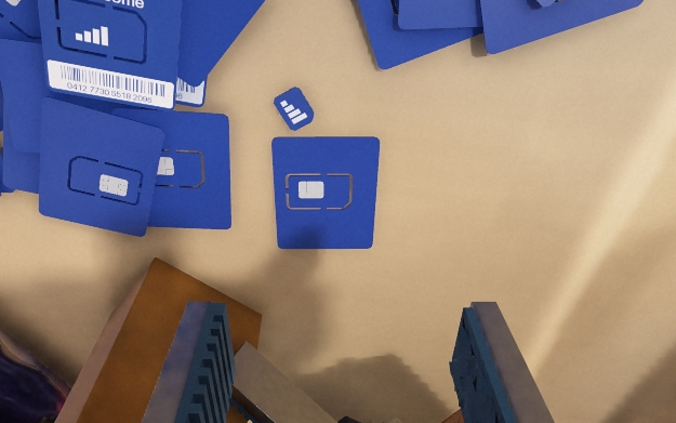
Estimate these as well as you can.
the blue sim card at 354,149 depth - 19 cm
the spot at 307,157 depth - 19 cm
the spot at 118,21 depth - 15 cm
the spot at 155,314 depth - 19 cm
the spot at 9,14 depth - 15 cm
the spot at 215,170 depth - 19 cm
